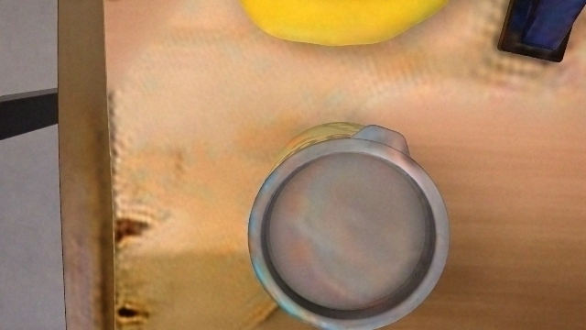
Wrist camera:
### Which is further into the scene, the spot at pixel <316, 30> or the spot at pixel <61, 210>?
spot at pixel <61, 210>

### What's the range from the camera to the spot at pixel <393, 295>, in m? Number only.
0.212

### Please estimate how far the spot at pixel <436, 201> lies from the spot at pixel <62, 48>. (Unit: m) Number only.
0.170

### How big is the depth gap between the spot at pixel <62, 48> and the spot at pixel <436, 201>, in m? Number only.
0.063

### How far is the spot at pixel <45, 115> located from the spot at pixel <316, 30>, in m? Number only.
0.510

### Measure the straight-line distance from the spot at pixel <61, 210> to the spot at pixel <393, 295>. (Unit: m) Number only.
0.155

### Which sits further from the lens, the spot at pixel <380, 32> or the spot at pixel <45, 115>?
spot at pixel <45, 115>

